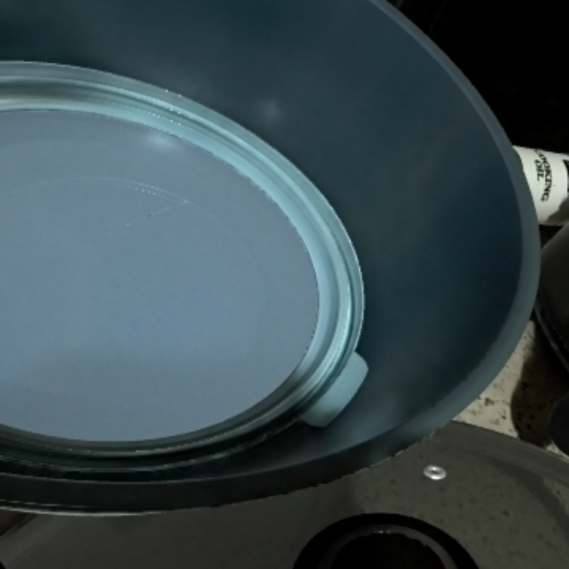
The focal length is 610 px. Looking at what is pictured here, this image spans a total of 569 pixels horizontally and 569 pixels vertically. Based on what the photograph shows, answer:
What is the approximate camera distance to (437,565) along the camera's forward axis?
0.14 m

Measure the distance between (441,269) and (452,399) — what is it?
0.368 ft

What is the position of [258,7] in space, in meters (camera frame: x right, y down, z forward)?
(-0.012, -0.143, 0.328)

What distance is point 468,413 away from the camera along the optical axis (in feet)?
1.05

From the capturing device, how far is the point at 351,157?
327mm

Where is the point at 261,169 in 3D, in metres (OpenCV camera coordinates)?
(-0.011, -0.061, 0.337)

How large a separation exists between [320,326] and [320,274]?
0.03m

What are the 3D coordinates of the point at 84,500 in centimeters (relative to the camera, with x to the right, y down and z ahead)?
(-3.7, 4.1, 11.9)

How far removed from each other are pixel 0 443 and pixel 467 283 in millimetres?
172

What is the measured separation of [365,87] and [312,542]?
0.24 m

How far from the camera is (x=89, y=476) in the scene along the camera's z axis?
0.629 ft

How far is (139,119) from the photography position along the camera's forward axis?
335mm

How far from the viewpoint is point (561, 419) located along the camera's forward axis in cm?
27.8

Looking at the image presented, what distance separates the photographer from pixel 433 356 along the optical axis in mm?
222

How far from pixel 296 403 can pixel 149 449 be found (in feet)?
0.18

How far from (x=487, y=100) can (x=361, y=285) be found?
0.668 feet

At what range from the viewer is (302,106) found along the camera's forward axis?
13.30 inches

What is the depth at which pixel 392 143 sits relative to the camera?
31.1 cm
